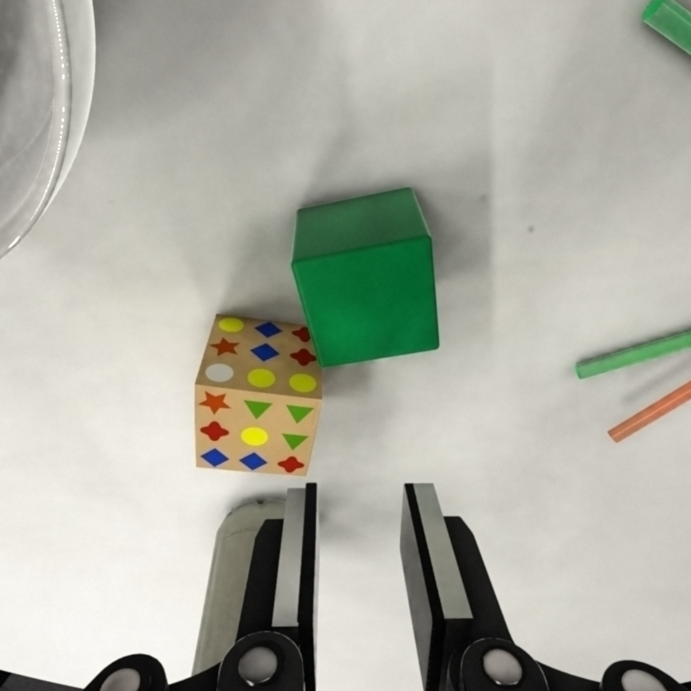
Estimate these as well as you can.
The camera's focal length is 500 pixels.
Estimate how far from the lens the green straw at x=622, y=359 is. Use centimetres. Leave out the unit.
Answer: 26.2
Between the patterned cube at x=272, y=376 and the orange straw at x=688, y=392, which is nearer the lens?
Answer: patterned cube
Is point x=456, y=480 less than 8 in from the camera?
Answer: Nope.
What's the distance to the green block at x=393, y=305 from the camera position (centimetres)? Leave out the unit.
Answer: 18.6
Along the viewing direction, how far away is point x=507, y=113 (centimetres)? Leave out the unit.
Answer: 19.5
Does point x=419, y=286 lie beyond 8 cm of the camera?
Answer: Yep.
